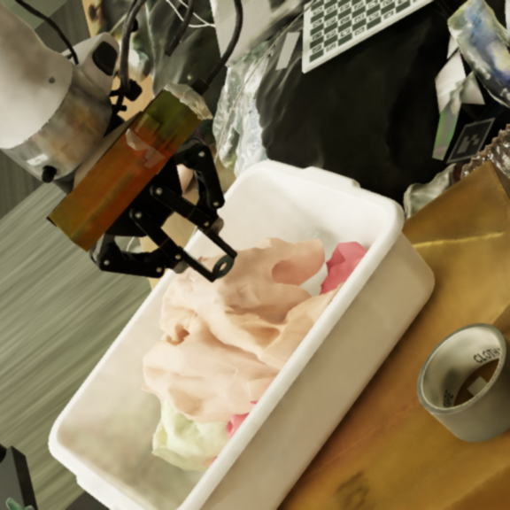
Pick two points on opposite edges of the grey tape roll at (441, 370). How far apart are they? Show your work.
True size ~ 9.4 cm
Edges: (463, 326), (463, 440)
Size in the image = 440 - 326 = 114 px
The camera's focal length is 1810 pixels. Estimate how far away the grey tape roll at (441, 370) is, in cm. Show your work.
Distance = focal length * true size / size in the image = 1810 * 9.4 / 114 = 149.2 cm
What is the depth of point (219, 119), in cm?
252.9
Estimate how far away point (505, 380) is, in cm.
144.5
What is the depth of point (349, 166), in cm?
218.2
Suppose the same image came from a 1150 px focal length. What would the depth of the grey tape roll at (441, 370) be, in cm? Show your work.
Distance = focal length * true size / size in the image = 1150 * 9.4 / 114 = 94.8 cm
